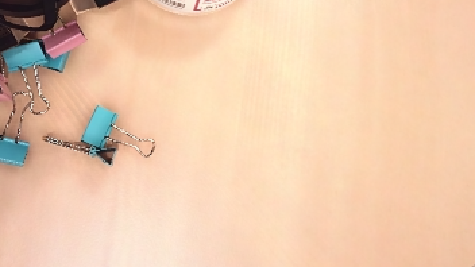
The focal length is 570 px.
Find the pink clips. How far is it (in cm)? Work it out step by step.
Location: (62, 43)
Edges: (43, 43), (78, 24)
Size in pixels = sqrt((78 - 43)**2 + (43 - 24)**2) = 40 px
True size ~ 2.6 cm
Distance = focal length * true size / size in pixels = 570 * 2.6 / 40 = 37.0 cm
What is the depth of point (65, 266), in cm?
36.6
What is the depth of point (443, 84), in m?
0.453
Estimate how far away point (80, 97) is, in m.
0.392
